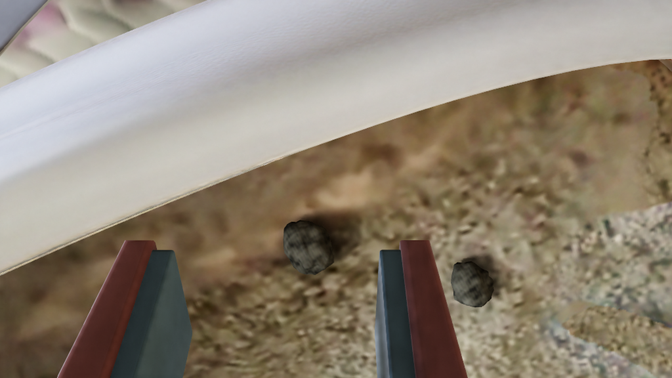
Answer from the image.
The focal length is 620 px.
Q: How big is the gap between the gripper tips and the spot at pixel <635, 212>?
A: Distance is 235 mm.
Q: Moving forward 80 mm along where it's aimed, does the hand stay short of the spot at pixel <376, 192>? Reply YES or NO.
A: YES.
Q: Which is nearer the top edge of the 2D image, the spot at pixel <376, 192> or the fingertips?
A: The spot at pixel <376, 192> is nearer the top of the 2D image than the fingertips.
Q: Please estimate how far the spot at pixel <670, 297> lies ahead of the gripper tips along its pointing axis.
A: 139 mm in the pointing direction.
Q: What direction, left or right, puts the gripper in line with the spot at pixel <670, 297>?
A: Right!
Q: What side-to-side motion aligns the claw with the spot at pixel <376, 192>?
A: 26 mm right to line up with the spot at pixel <376, 192>.
